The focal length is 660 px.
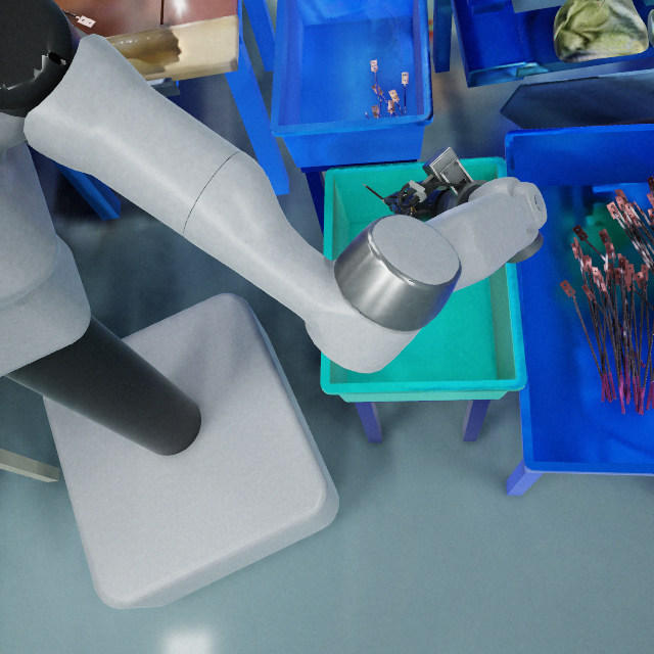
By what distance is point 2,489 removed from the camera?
5.270 feet

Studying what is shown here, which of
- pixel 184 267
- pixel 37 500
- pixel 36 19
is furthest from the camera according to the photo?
pixel 184 267

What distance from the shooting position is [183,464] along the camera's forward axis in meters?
1.29

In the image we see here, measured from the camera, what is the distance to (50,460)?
1.62 metres

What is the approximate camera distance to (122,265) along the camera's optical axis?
1798 millimetres

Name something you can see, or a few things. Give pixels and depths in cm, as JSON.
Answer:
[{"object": "blue bin", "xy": [311, 113], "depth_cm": 141.5}, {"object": "crumpled cloth", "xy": [586, 36], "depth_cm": 121.2}]

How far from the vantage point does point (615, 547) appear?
1.38 meters

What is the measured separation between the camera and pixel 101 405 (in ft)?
3.21

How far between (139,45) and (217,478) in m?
0.77

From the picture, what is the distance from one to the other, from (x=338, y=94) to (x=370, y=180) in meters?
0.34

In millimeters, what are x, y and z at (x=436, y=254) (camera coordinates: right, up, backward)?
(89, 59, -539)

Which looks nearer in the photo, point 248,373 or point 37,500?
point 248,373

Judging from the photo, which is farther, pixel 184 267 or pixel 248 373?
pixel 184 267

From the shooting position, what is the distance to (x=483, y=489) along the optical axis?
145.5 centimetres

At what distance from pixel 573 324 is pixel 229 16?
0.77m

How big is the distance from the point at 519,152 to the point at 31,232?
897 mm

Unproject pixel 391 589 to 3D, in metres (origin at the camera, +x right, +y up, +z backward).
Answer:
(0.138, -0.557, -1.406)

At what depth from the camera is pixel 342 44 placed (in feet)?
4.84
